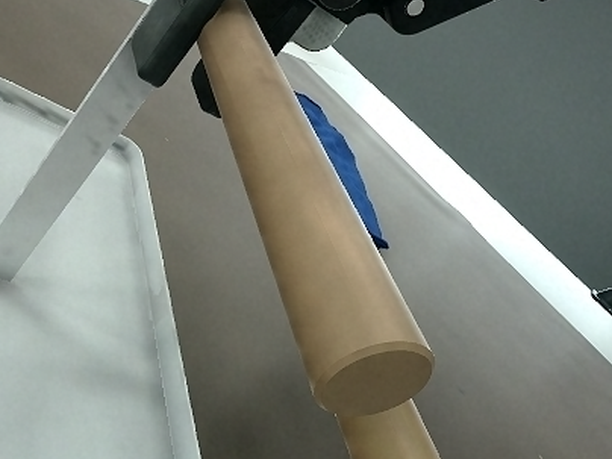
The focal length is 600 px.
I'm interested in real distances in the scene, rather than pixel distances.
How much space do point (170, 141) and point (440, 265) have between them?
17.43 inches

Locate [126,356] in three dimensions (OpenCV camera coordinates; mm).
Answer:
(-69, 47, 227)

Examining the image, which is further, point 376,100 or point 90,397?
point 376,100

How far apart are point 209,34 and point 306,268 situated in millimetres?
70

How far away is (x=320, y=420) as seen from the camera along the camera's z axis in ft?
1.313

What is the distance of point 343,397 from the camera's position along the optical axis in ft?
0.252

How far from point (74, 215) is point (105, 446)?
0.351 feet

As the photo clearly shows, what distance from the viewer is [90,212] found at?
0.269m

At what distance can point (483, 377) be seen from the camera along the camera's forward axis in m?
0.656

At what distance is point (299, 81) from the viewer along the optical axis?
1.076 meters

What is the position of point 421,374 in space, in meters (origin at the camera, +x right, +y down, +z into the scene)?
(0.013, 0.017, 0.078)

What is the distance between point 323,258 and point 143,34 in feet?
0.300

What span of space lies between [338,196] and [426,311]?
0.604 metres

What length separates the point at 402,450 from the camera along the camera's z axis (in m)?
0.115

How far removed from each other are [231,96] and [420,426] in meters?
0.070

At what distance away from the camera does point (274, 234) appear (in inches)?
3.46

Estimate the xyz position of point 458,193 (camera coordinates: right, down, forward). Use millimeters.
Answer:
(306, -85, 1335)

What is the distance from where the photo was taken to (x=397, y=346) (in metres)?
0.073

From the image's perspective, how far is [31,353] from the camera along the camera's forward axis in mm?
195
